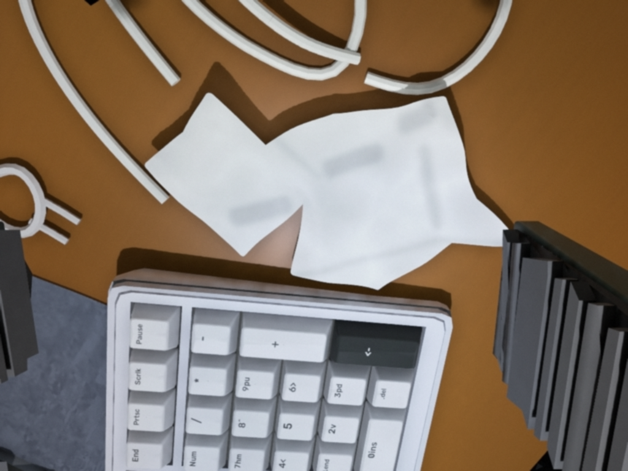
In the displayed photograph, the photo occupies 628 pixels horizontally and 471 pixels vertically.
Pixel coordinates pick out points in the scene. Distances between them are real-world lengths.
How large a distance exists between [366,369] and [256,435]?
5.5 cm

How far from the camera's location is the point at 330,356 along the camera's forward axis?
233 mm

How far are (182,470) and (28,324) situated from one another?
17.8cm

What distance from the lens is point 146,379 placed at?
0.222 m

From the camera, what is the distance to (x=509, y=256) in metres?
0.084

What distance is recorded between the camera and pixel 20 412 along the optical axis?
0.880 ft

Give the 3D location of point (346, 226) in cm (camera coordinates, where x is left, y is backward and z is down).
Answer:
(-1.4, -23.1, -0.4)

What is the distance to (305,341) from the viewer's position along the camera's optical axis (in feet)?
0.728

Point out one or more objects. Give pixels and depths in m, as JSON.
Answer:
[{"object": "crumpled white tissue", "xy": [390, 186], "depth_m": 0.230}, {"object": "white cable", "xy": [27, 10], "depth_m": 0.210}, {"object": "white pronged ring", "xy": [42, 200], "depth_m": 0.231}]

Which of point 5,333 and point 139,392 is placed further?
point 139,392

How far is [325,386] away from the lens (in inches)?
9.34

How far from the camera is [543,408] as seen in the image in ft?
0.233

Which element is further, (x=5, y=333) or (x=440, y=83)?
(x=440, y=83)

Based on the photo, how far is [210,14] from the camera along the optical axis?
209 millimetres

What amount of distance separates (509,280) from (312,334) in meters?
0.143

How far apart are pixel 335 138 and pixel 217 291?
79mm

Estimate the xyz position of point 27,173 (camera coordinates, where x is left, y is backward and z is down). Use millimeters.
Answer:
(120, -228, -26)
